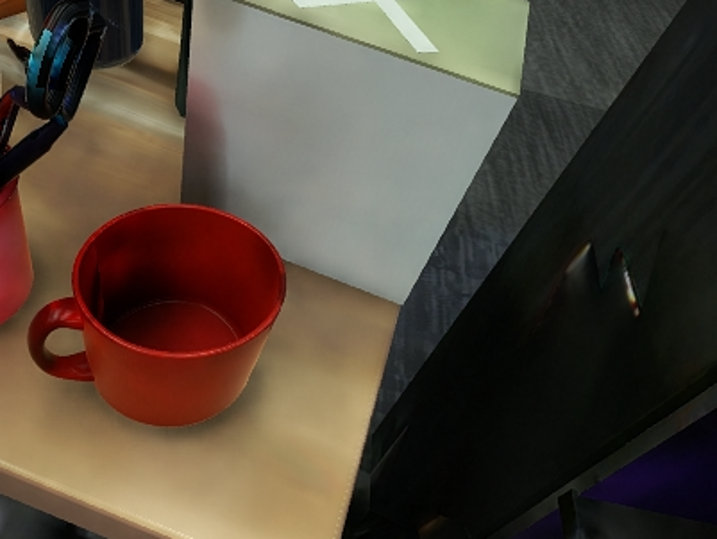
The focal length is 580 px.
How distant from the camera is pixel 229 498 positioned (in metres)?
0.27

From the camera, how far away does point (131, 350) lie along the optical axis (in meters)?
0.22

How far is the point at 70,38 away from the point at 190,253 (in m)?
0.12

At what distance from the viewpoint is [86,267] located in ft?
0.84

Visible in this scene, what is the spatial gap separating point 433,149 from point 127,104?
27.0cm

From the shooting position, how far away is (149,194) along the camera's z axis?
390 millimetres

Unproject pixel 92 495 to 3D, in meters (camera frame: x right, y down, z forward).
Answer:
(-0.123, 0.105, 0.253)

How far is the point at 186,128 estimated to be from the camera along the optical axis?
0.33 meters

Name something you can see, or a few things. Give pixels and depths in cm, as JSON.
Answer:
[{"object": "red mug", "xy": [145, 330], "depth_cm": 31.1}, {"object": "white box", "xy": [367, 149], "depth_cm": 31.4}, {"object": "scissors", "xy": [58, 92], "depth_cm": 23.0}]

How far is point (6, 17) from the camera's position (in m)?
0.48

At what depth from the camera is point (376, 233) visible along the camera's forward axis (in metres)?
0.35

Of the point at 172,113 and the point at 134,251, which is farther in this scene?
the point at 172,113

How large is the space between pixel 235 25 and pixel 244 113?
0.153 feet

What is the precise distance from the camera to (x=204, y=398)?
262mm

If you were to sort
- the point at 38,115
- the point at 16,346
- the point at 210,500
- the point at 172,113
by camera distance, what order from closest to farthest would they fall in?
the point at 38,115, the point at 210,500, the point at 16,346, the point at 172,113

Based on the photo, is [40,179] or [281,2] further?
[40,179]

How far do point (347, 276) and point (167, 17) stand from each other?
1.131 feet

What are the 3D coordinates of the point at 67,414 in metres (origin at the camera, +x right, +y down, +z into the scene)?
(-0.146, 0.073, 0.274)
